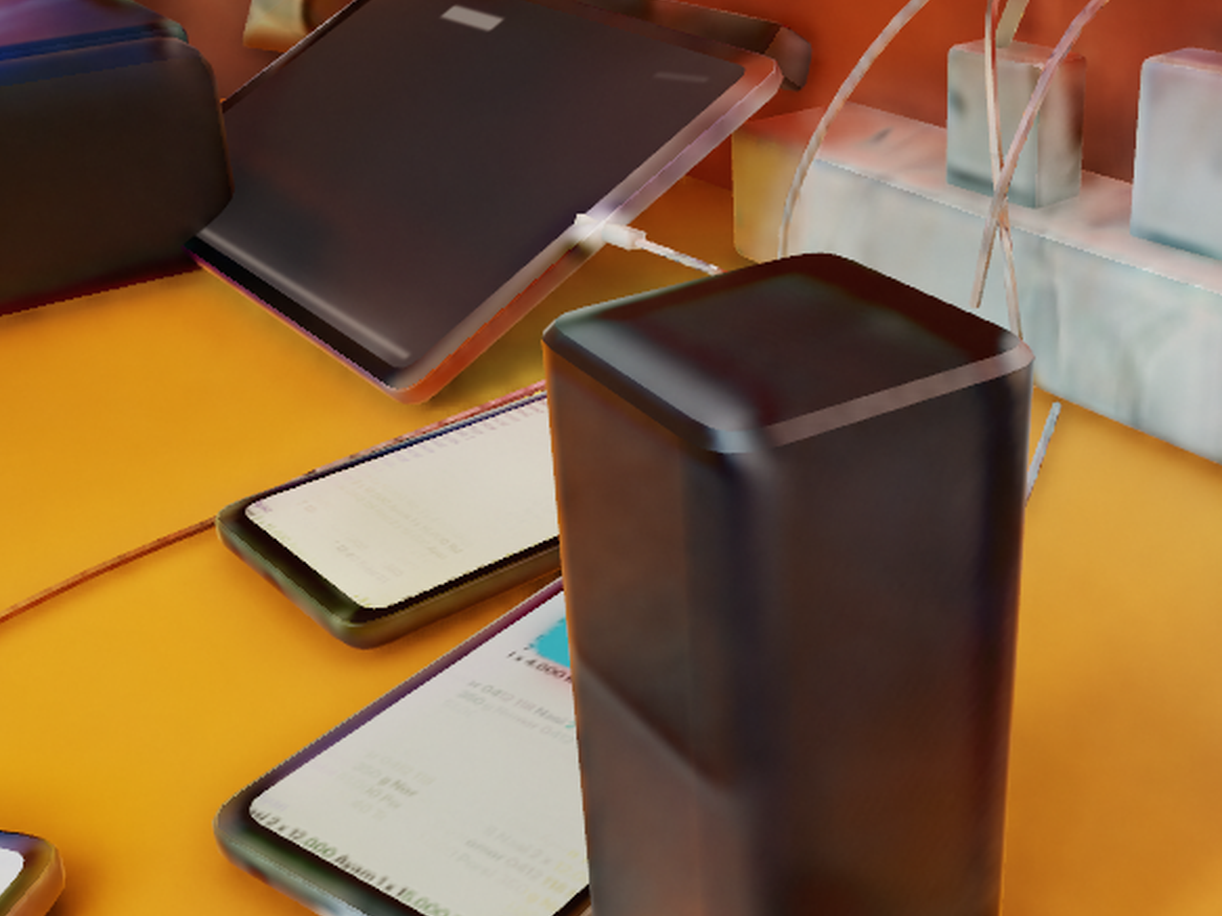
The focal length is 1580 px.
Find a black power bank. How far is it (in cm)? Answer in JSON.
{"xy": [740, 548], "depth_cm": 19.7}
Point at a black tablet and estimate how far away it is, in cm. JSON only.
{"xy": [380, 254], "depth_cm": 56.1}
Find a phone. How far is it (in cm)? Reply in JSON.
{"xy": [388, 543], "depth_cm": 41.2}
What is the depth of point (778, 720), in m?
0.21
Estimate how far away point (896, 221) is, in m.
0.54
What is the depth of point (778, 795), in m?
0.21
